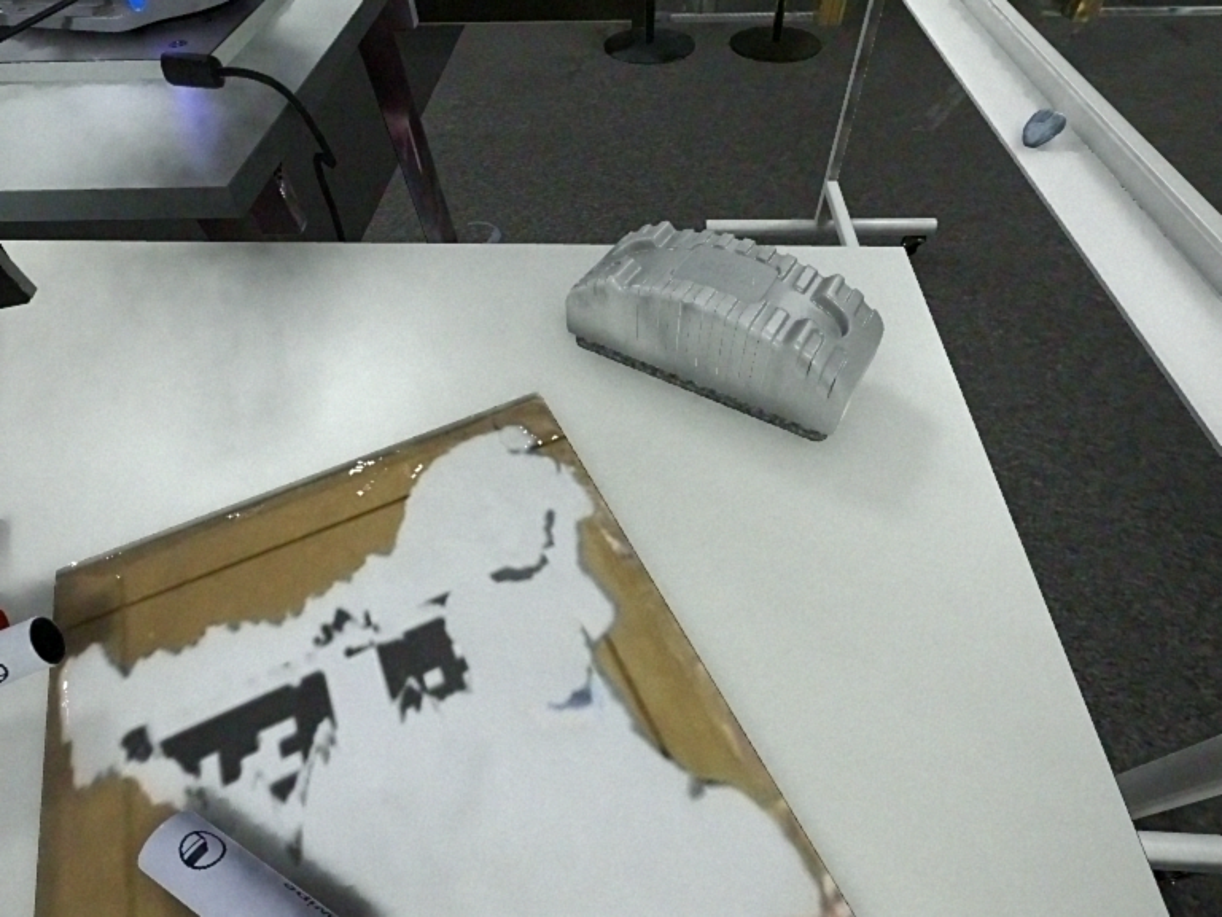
Question: What's the real length of the grey whiteboard eraser, longest dimension?
Answer: 12.9 centimeters

Question: The grey whiteboard eraser: how wide?
Answer: 7.4 centimeters

Question: I want to know how far the grey whiteboard eraser located at (802, 338) is from the marker located at (43, 651).
Answer: 29.2 centimeters

